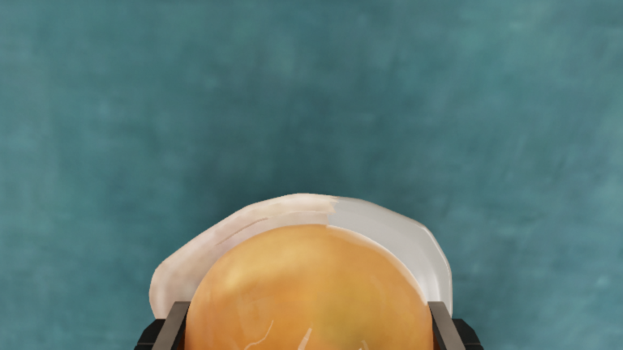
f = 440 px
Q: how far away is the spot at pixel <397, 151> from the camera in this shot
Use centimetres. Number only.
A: 16.8
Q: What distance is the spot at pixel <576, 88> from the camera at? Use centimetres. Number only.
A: 15.9
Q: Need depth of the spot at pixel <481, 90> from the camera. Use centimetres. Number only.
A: 16.0
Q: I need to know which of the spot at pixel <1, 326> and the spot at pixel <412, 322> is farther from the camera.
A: spot at pixel <1, 326>
